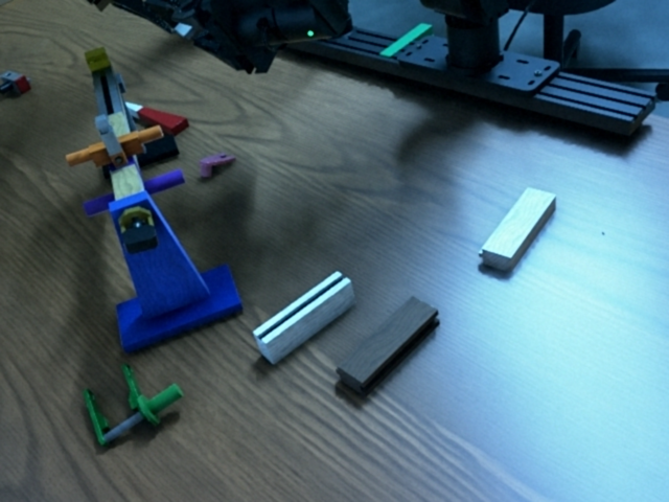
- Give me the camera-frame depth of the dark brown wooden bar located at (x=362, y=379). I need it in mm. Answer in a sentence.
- Its depth is about 613 millimeters.
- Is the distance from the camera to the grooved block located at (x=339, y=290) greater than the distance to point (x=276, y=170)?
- no
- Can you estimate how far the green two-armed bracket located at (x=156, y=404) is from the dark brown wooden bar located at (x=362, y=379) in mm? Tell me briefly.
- Roughly 178 millimeters.
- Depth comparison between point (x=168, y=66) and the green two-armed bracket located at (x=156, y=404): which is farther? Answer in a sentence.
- It's point (x=168, y=66).
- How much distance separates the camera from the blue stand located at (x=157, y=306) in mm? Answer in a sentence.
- It's about 721 millimeters away.
